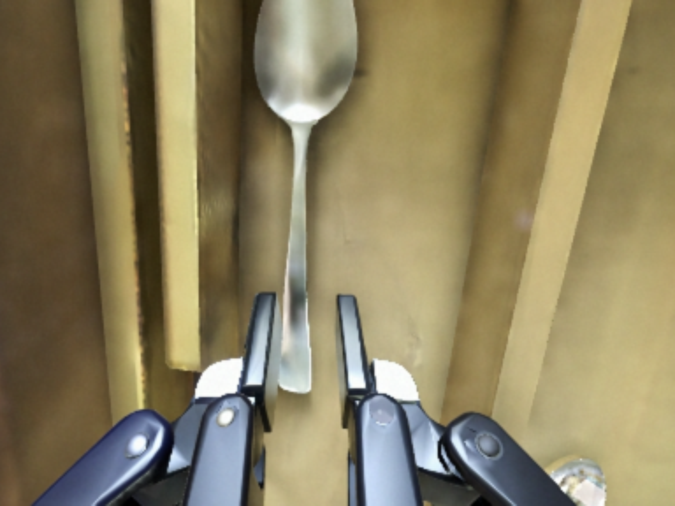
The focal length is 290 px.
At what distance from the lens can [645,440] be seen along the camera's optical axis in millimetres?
120

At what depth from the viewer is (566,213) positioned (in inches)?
2.88

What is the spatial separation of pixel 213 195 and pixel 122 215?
2.7 cm

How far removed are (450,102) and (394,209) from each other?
3.9 centimetres

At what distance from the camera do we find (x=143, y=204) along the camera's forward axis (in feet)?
0.271

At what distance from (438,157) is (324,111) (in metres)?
0.043

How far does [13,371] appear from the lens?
0.201 feet

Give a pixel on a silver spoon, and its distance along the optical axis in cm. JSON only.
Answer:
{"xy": [306, 53], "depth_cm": 9.7}

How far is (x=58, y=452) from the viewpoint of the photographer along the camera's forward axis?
75 millimetres

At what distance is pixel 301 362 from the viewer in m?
0.115

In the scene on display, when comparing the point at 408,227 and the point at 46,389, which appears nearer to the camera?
the point at 46,389

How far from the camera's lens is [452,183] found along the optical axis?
0.105 meters

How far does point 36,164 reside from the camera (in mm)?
63

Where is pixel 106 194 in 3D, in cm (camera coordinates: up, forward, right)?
(1.8, 7.9, -6.9)

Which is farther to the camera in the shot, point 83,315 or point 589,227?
point 589,227

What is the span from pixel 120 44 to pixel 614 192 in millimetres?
157

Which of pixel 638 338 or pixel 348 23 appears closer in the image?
pixel 348 23

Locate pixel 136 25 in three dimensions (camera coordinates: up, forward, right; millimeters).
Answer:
(64, 74, -56)
